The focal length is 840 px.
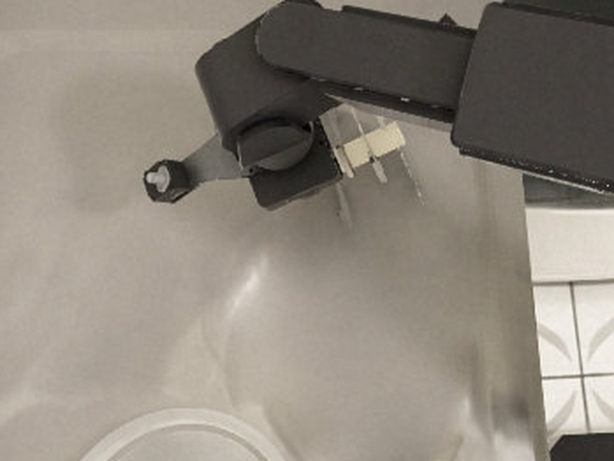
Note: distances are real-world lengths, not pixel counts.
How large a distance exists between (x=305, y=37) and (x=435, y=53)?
0.088 meters

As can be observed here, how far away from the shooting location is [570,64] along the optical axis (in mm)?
405

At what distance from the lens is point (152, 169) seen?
25.93 inches

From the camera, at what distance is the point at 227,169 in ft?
2.143

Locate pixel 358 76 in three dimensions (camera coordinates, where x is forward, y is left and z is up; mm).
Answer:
(492, -31, 91)

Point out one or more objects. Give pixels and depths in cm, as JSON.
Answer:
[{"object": "chopper blade", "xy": [356, 150], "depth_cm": 73.2}]

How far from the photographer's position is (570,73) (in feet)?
1.328

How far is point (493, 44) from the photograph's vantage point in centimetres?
42.6

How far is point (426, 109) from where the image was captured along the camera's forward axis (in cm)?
47.8

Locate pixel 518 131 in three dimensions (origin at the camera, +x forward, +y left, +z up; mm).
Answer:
(418, -108, 51)

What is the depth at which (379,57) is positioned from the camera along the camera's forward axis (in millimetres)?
486

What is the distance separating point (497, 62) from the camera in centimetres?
42.5
